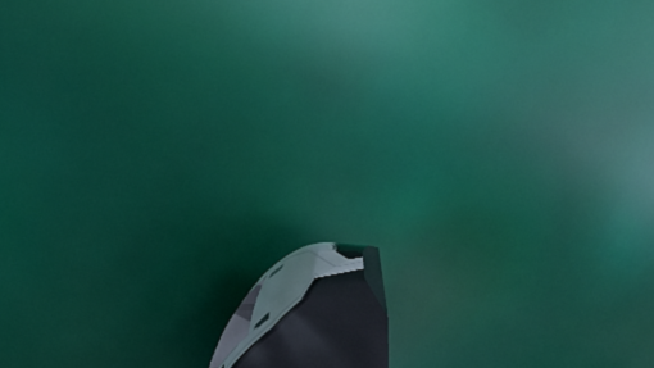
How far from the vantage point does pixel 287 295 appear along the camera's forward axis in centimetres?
14.0

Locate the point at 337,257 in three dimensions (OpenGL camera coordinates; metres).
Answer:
(0.003, -0.017, -0.147)

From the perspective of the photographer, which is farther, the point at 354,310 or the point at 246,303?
the point at 246,303

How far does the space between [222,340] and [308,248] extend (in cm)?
3.8

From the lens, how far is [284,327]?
13.4 cm

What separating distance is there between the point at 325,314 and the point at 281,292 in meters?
0.01

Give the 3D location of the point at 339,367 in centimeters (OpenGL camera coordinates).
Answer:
(0.3, -3.8, -13.1)

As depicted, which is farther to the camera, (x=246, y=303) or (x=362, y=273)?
(x=246, y=303)

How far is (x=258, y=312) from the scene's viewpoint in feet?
0.47

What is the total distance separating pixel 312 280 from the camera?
0.456ft

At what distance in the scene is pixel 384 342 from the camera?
133mm

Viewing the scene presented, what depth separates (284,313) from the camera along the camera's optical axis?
13.5 cm

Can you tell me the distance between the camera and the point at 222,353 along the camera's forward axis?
6.74 inches

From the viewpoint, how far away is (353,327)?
0.439ft

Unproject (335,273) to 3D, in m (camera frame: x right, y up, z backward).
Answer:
(0.002, -0.020, -0.141)

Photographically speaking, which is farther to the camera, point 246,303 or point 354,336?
point 246,303

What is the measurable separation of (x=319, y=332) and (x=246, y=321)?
0.127ft

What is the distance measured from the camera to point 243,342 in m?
0.14

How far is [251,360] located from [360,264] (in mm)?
32
